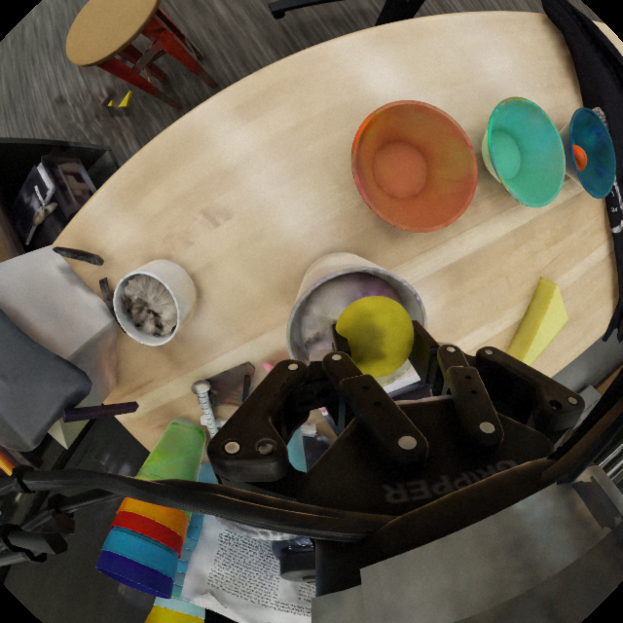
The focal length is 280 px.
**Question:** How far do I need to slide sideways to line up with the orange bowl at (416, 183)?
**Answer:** Right by 74 mm.

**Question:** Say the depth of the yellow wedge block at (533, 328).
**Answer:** 304 mm.

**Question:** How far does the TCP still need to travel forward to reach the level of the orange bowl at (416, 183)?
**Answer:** 144 mm.

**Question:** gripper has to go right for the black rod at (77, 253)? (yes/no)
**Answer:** No.

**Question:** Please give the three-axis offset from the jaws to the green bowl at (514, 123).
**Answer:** Right by 195 mm / up by 198 mm / forward by 123 mm.

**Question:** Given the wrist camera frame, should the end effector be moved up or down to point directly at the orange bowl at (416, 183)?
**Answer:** Up.

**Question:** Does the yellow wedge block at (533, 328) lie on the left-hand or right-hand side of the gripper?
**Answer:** Right.

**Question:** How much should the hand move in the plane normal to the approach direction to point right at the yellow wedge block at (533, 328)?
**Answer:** Right by 267 mm / down by 56 mm.

